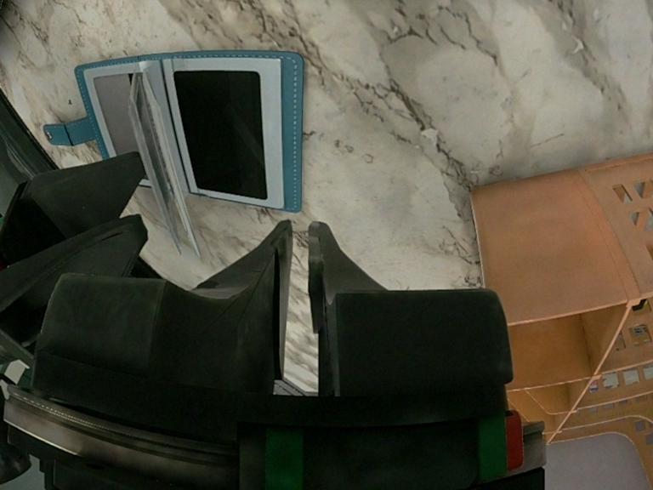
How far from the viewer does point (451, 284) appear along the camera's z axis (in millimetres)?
234

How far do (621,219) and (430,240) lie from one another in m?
0.122

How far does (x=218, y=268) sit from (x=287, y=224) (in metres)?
0.176

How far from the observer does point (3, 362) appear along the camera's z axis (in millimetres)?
112

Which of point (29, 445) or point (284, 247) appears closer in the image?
point (29, 445)

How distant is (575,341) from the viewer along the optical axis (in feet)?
0.493

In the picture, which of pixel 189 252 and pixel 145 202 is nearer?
pixel 145 202

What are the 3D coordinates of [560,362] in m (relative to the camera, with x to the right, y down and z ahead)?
(0.140, 0.070, 0.148)

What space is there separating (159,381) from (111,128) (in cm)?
22.9

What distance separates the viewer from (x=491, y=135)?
0.144 m

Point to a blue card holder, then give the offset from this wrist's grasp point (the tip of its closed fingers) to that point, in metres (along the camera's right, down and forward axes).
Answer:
[285, 76], offset (-0.010, -0.072, 0.003)

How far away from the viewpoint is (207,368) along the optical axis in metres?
0.048

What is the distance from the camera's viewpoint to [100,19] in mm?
129

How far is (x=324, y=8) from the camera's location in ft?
0.387

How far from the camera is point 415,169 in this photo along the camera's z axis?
17.1 cm

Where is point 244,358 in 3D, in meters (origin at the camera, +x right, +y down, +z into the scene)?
(-0.020, 0.027, 0.072)

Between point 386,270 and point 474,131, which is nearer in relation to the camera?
point 474,131

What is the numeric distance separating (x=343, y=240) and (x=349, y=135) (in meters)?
0.082
